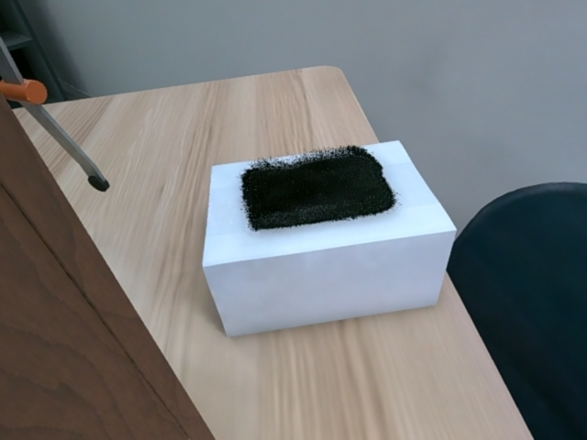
**Judging by depth only, is point [43, 175] nearer to the viewer than the white box at [379, 247]?**
yes

**From the camera, how far is point [117, 345]? (Unit: metres) No need to be exact. Reply in plain English.**
From where the picture was taken, point [117, 345] is about 0.10 metres away.

**Okay, how far behind point [110, 276] does point [264, 67] sit? (Unit: metres) No need to be exact. Reply in plain English.**
The distance from the camera to point [264, 67] exceeds that to point [110, 276] by 1.07 metres.

**For this image, is point [565, 410] less than 0.6 metres away from the camera?**
yes

**Guess how far point [11, 195] is from the lens. (Unit: metres) No need to be exact. Reply in plain English.**
The estimated depth of point [11, 195] from the camera is 0.06 metres.

